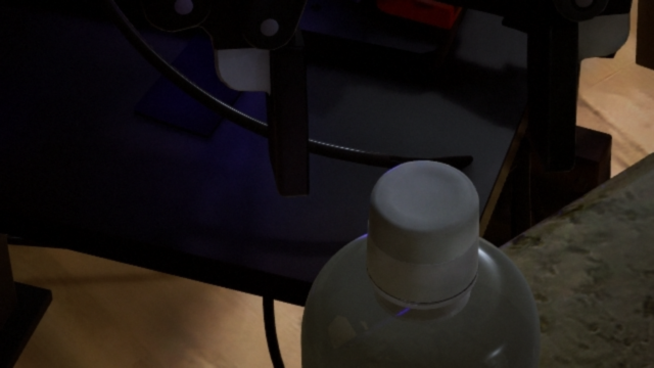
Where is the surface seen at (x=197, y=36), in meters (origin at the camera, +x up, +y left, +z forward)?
(0.067, 0.059, 0.946)

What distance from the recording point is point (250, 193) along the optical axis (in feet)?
2.865

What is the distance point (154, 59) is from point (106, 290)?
0.965 meters

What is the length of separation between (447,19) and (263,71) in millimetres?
482

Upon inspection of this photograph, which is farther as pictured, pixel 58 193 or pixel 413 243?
pixel 58 193

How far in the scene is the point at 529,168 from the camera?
0.940 m

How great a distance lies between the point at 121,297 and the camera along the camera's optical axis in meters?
1.811

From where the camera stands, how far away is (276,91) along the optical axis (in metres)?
0.450

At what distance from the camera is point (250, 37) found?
439 mm

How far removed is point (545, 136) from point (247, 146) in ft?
1.434

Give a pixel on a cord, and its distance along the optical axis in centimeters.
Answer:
(130, 35), 87.5 centimeters

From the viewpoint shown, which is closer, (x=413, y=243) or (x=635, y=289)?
(x=413, y=243)

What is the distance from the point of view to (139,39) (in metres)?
0.874

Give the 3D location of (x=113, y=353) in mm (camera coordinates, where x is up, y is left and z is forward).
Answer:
(-143, 181, 1764)

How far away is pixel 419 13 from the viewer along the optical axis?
929 millimetres

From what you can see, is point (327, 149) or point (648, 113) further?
point (648, 113)

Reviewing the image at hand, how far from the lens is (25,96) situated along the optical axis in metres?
0.920

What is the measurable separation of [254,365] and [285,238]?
909 mm
